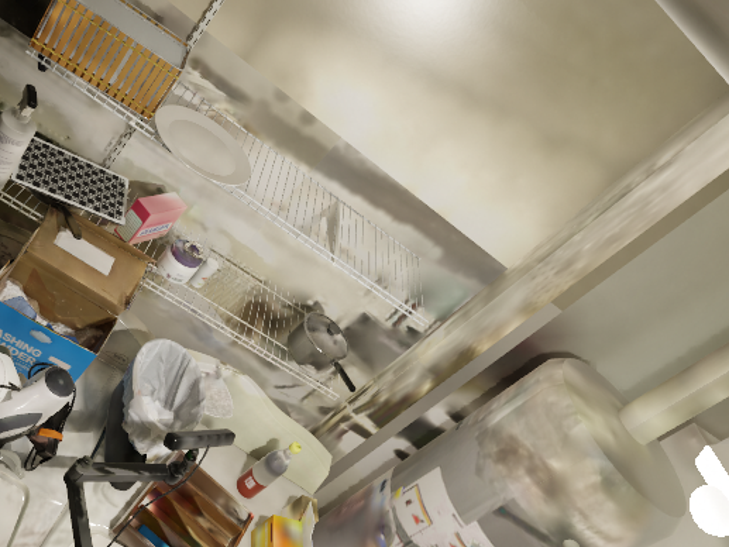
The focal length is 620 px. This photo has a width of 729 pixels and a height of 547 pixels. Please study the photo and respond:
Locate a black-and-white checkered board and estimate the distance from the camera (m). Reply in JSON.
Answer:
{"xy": [96, 186], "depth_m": 1.688}

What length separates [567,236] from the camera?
6.383 feet

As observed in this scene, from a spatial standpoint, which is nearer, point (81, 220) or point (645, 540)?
point (81, 220)

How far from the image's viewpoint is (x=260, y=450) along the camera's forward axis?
196.1 centimetres

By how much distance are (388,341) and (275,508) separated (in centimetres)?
69.8

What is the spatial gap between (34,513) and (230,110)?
3.745 ft

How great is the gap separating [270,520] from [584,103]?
4.759 feet

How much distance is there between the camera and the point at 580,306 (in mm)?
2197

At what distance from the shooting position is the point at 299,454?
1997 millimetres

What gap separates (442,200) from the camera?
194.3 centimetres

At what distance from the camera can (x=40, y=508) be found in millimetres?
1436

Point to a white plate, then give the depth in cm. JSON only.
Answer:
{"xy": [193, 127], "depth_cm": 155.3}

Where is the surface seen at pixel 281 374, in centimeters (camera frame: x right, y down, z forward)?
(-31.7, 38.2, 236.8)

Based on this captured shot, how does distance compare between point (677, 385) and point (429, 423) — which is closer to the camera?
point (677, 385)

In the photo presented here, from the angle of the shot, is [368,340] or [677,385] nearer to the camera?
[677,385]

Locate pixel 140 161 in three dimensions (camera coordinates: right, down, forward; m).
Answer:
(-0.677, -0.338, 1.842)

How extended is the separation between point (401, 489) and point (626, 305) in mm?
997

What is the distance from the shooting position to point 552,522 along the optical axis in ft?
5.947

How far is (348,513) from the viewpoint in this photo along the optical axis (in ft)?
7.610

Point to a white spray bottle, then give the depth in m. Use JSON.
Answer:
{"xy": [6, 131], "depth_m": 1.385}
